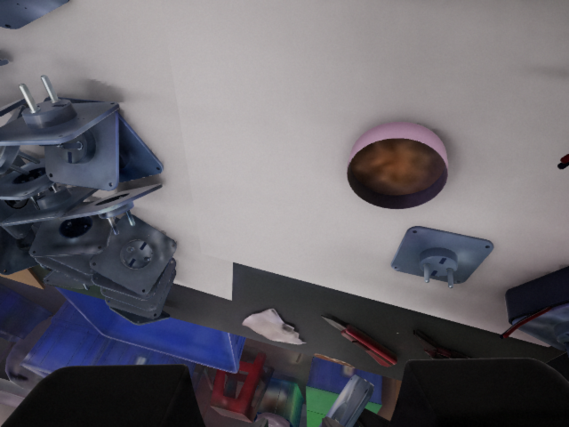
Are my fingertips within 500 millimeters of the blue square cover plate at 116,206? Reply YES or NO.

YES.

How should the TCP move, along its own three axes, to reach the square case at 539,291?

Right by 194 millimeters; down by 18 millimeters; forward by 133 millimeters.

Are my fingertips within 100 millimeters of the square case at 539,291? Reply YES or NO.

NO.

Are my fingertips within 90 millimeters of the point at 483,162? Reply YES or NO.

NO.

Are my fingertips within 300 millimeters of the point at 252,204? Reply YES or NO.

YES.

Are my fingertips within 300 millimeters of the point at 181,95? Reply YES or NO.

YES.

